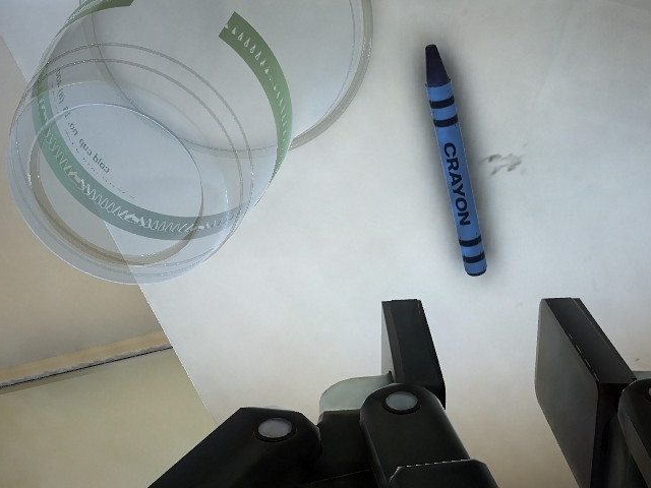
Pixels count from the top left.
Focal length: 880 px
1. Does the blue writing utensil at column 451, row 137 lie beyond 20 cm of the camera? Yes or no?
Yes
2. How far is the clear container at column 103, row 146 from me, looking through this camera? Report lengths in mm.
It's 196 mm away.
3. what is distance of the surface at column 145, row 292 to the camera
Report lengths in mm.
That's 350 mm.
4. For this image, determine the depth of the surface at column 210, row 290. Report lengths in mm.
Roughly 345 mm from the viewpoint.
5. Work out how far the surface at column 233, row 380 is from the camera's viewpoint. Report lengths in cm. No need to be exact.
Somewhere near 37 cm.
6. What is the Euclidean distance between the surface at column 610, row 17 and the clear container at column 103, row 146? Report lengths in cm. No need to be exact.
Best guess: 16 cm.
